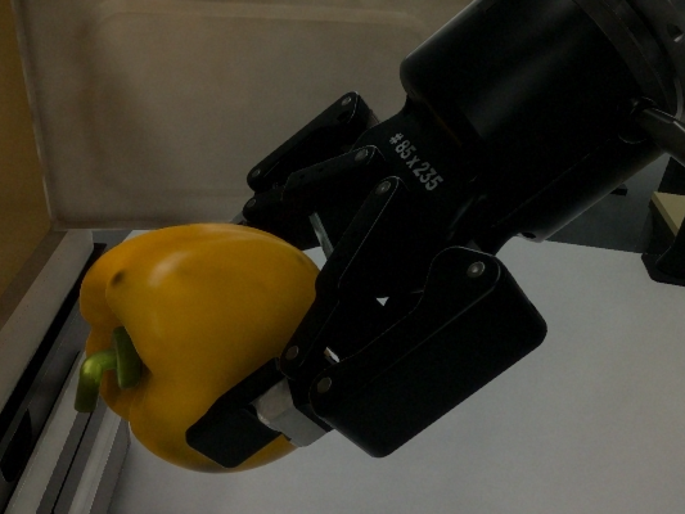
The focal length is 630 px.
Based on this photo, what's the distance between point (x=596, y=113) and point (x=400, y=495)? (Unit: inches) Roughly is fine. Return JSON.
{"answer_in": 18}
Based on this photo, what's the distance between point (x=163, y=446) and point (x=274, y=285)? (Unit: inches) Roughly is fine. Return JSON.
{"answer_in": 2}
Based on this photo, what's the distance between point (x=350, y=37) and point (x=546, y=184)? (Unit: inches) Roughly is fine. Return JSON.
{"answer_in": 9}
How far away does point (x=546, y=184) sit from the point where this was shot? (Unit: inches) Roughly is fine. Return JSON.
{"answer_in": 7}
How far from the camera would you say point (x=596, y=113) is? (Unit: inches) Roughly is fine. Return JSON.
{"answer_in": 7}
What distance separates point (x=350, y=37) from the camera? (Unit: inches) Roughly is fine. Return JSON.
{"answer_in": 14}
